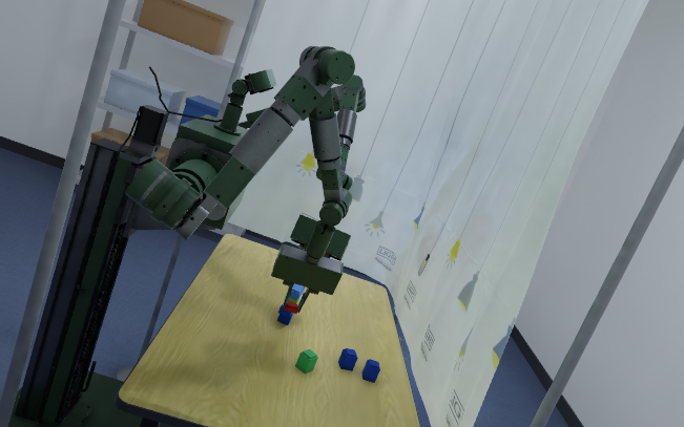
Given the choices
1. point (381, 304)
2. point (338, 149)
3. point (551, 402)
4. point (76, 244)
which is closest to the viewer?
point (551, 402)

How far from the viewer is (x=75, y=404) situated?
1.60 metres

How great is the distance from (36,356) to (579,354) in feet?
4.36

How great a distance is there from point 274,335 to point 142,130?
603 mm

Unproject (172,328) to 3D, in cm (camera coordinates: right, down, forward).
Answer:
(-38.6, 26.4, 129.9)

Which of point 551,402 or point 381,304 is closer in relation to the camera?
point 551,402

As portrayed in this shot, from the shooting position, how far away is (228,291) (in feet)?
5.19

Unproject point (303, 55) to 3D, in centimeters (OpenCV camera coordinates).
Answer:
(-7.7, -31.6, 111.3)

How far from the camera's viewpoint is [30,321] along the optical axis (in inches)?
36.63

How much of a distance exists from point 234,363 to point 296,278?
232 millimetres

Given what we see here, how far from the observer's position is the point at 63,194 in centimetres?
87.5

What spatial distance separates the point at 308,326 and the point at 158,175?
0.70m

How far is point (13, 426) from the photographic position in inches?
59.35

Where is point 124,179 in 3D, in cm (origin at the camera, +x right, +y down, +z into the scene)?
(-51.8, -8.0, 134.8)

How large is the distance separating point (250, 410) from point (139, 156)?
0.65m

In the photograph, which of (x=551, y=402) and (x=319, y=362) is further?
(x=319, y=362)

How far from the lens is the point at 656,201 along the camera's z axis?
0.88m

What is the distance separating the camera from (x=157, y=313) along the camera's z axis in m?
2.18

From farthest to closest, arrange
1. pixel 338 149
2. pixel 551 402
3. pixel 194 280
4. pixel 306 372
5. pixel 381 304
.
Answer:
1. pixel 381 304
2. pixel 194 280
3. pixel 306 372
4. pixel 338 149
5. pixel 551 402

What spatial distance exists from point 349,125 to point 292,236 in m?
0.36

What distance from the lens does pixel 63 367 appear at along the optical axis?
1.48m

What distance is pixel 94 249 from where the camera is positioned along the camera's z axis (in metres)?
1.39

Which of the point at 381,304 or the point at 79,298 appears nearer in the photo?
the point at 79,298
